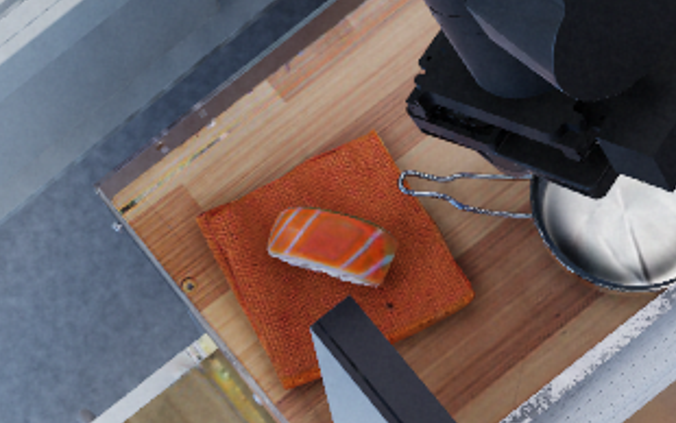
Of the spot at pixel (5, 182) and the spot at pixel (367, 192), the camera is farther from the spot at pixel (5, 182).
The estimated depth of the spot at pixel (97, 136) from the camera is 122.5 centimeters.
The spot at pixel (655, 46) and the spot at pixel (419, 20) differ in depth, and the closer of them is the spot at pixel (655, 46).
